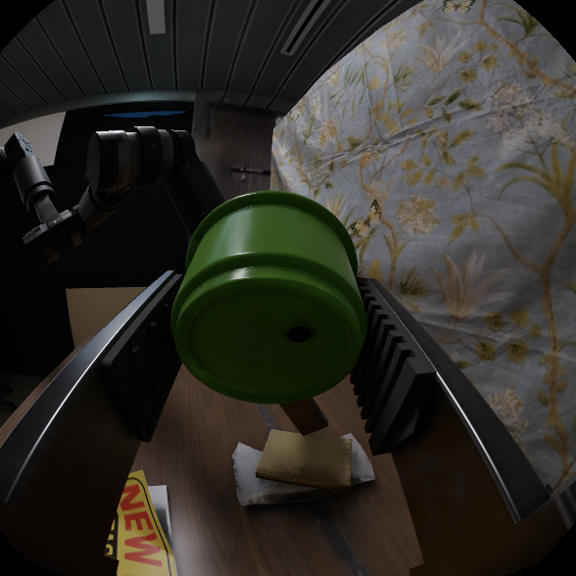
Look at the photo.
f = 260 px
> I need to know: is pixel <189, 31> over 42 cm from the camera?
Yes
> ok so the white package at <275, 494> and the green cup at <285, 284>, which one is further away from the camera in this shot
The white package
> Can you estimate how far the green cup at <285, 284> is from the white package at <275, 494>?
26.7 cm
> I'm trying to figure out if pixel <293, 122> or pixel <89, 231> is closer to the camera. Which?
Pixel <89, 231>
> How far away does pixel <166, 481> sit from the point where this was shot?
21.5 cm
